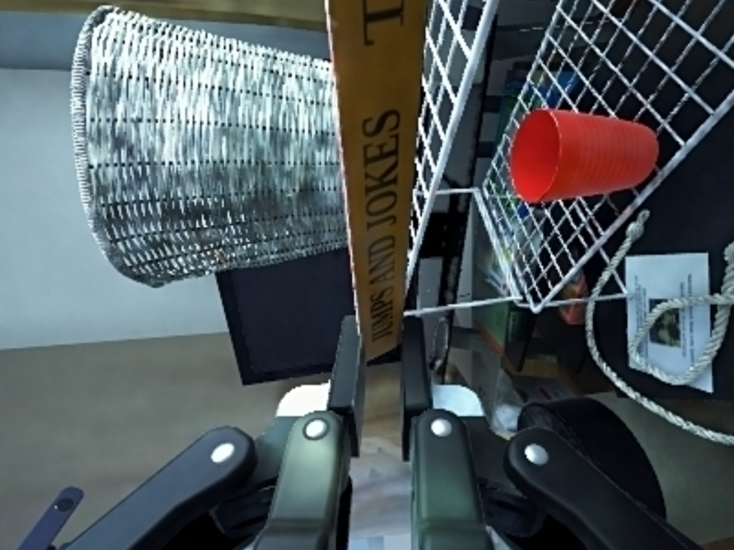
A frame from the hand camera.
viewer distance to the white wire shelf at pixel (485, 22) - 184 millimetres
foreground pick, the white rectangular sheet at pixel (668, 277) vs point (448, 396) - Point (448, 396)
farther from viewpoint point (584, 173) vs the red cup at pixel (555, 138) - The red cup at pixel (555, 138)
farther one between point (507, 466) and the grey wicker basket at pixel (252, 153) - The grey wicker basket at pixel (252, 153)
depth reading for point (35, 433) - 1521 millimetres
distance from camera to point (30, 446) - 1501 millimetres
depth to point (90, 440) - 1497 millimetres
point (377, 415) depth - 1494 millimetres
